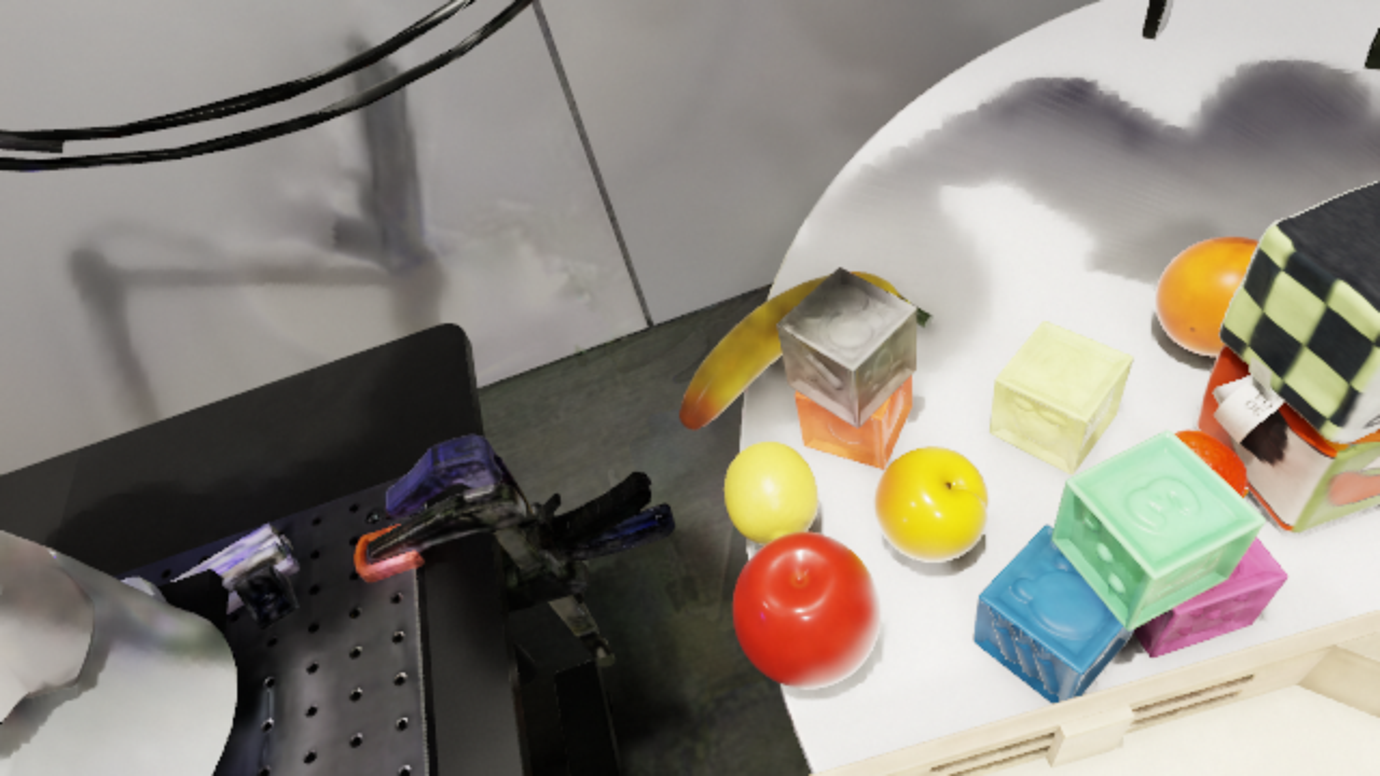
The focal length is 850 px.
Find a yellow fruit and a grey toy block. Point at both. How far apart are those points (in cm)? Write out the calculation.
Yellow fruit: pixel (928, 481), depth ≈ 44.1 cm
Grey toy block: pixel (854, 371), depth ≈ 43.6 cm
Gap in the image plane ≈ 6.9 cm
Depth gap = 44.1 - 43.6 = 0.5 cm
Total distance = √(gap in the image plane² + depth gap²) = √(6.9² + 0.5²) = 6.9 cm
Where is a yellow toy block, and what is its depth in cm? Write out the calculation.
Location: (1051, 369)
Edges: (1028, 452), (1085, 336)
Span in pixels = √((1085 - 1028)² + (452 - 336)²) = 129 px
Actual span ≈ 7.4 cm
Distance from the camera = focal length × actual span / span in pixels = 850 × 7.4 / 129 = 48.8 cm
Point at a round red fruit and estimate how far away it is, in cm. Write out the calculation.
Location: (813, 621)
Edges: (750, 556), (860, 665)
Span in pixels = √((860 - 750)² + (665 - 556)²) = 155 px
Actual span ≈ 7.5 cm
Distance from the camera = focal length × actual span / span in pixels = 850 × 7.5 / 155 = 41.1 cm
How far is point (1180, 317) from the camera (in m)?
0.49
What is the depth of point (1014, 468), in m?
0.50
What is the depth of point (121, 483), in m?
0.62
